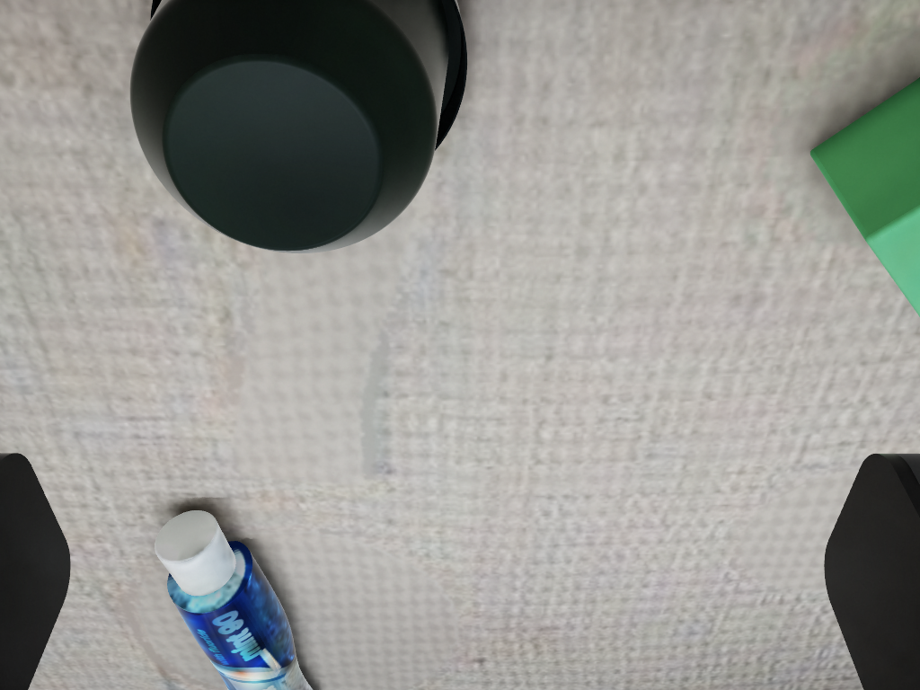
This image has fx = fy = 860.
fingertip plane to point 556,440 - 0.178 m
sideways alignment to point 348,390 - left 0.041 m
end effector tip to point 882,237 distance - 0.176 m
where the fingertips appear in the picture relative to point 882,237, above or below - below
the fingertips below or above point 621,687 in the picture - above
